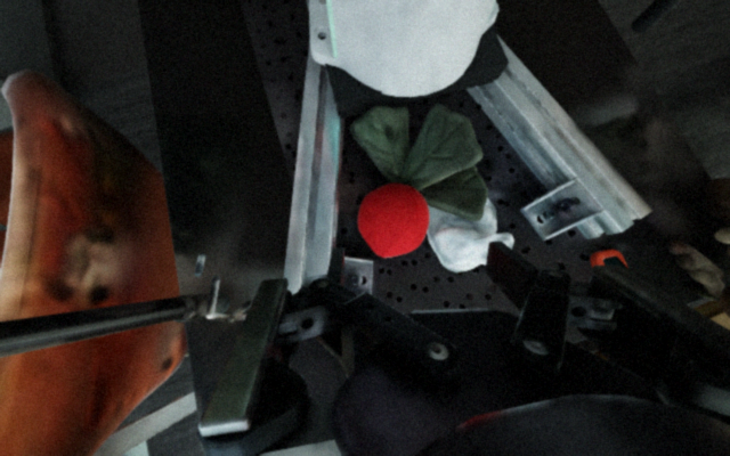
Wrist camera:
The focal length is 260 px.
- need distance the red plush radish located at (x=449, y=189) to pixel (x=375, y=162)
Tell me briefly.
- About 0.077 meters apart.
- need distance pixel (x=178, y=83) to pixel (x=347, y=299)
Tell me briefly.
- About 0.383 meters apart.
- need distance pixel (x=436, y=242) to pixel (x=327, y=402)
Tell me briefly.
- About 0.208 meters apart.
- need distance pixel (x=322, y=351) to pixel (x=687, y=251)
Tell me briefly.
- About 0.385 meters apart.
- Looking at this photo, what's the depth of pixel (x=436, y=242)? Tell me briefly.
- Close to 0.258 meters.
